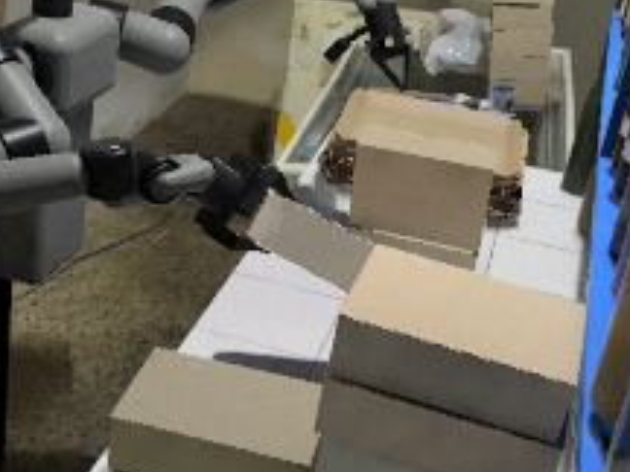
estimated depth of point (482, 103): 2.992 m
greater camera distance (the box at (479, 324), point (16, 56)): point (16, 56)
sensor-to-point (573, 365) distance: 1.074 m
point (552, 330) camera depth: 1.125 m
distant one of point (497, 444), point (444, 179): point (444, 179)
